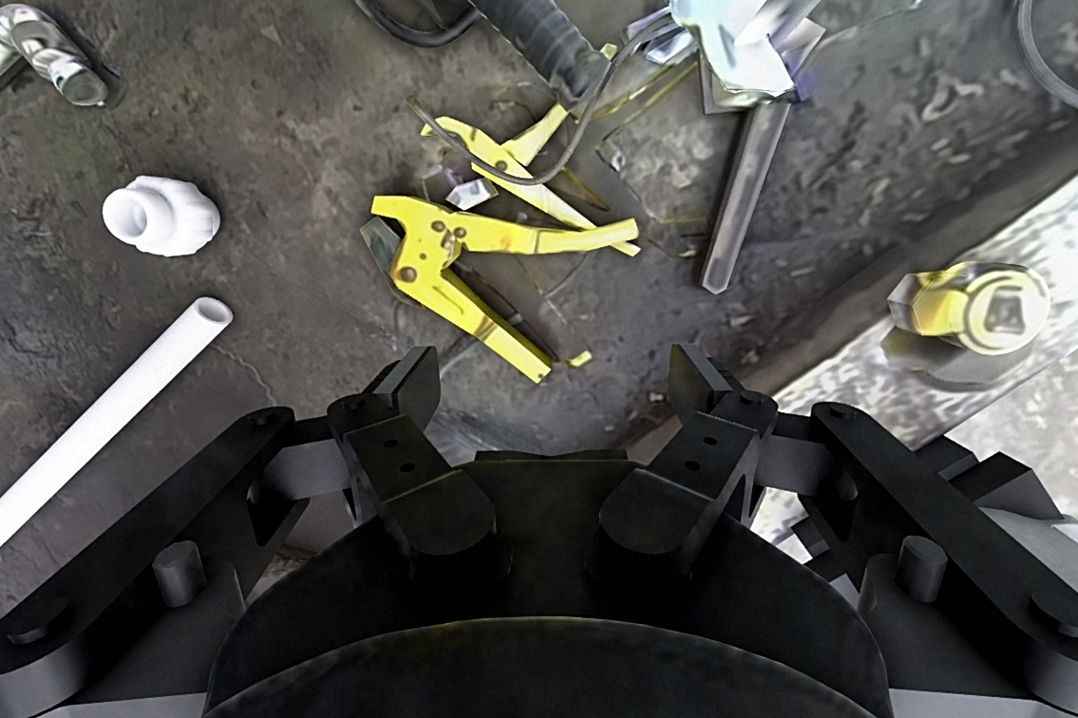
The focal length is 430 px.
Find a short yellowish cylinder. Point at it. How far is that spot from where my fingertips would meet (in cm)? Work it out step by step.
Where the fingertips would meet: pixel (554, 366), depth ≈ 15.5 cm
Short yellowish cylinder: pixel (1007, 297), depth ≈ 28.4 cm
Forward = object depth - fingertip depth = 28.4 - 15.5 = 12.9 cm
Right of the fingertips ≈ 29.9 cm
Down from the fingertips ≈ -2.6 cm
Distance = √(forward² + right² + down²) = √(12.9² + 29.9² + (-2.6)²) = 32.7 cm
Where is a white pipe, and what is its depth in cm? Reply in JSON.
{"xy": [189, 325], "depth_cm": 38.5}
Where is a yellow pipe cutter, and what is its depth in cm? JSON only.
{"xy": [425, 252], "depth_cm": 36.8}
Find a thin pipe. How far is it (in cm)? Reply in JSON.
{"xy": [11, 36], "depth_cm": 34.1}
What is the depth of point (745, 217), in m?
0.35
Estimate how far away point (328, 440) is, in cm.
9.9
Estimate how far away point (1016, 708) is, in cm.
5.1
